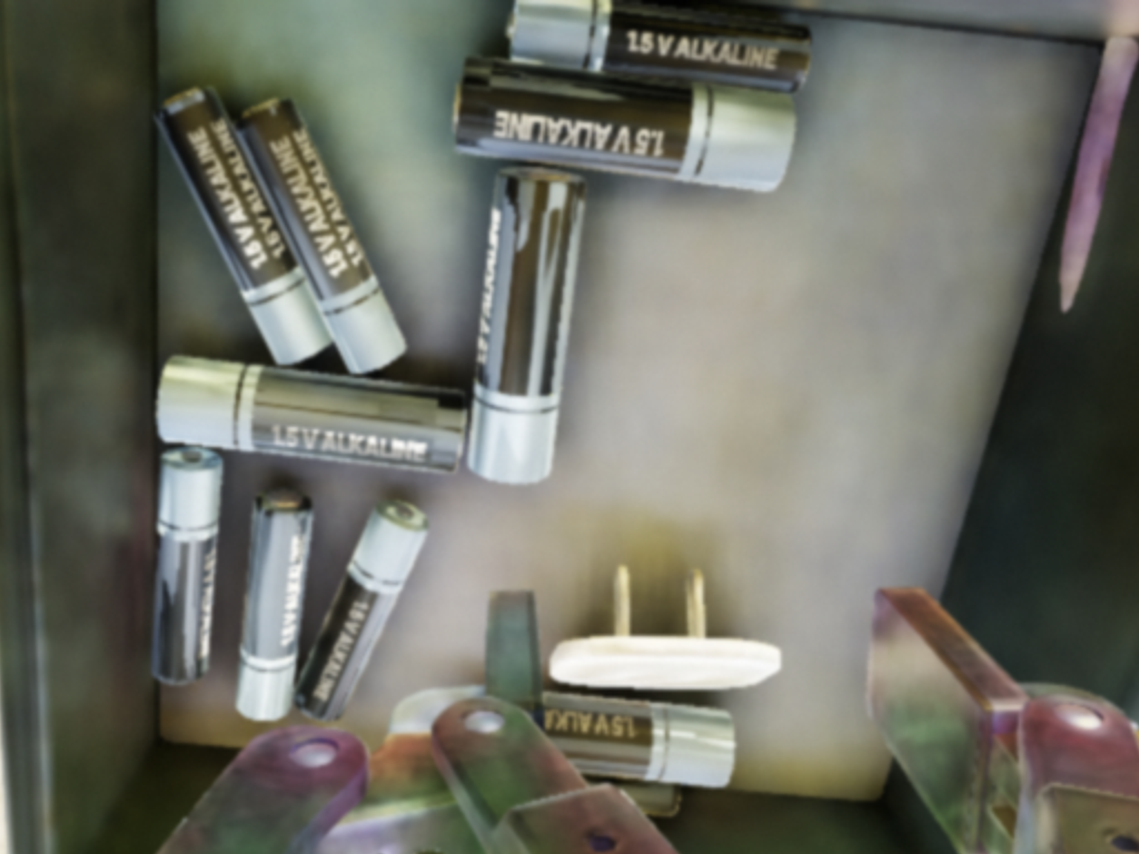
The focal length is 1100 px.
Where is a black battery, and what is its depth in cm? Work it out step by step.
Position in the image: (514, 419)
Edge pixels: (504, 482), (543, 169)
Span in pixels = sqrt((543 - 504)^2 + (482 - 169)^2) = 315 px
Real span: about 5.0 cm
Depth = focal length * real span / span in pixels = 1100 * 5.0 / 315 = 17.5 cm
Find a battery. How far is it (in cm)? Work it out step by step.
Position in the image: (372, 345)
Edge pixels: (259, 104), (382, 366)
Span in pixels = sqrt((382 - 259)^2 + (366 - 104)^2) = 289 px
Real span: about 4.4 cm
Depth = focal length * real span / span in pixels = 1100 * 4.4 / 289 = 16.7 cm
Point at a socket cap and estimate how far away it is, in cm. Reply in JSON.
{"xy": [610, 654], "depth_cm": 17.8}
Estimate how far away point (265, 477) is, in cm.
19.6
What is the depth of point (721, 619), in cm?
20.6
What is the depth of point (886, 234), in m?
0.179
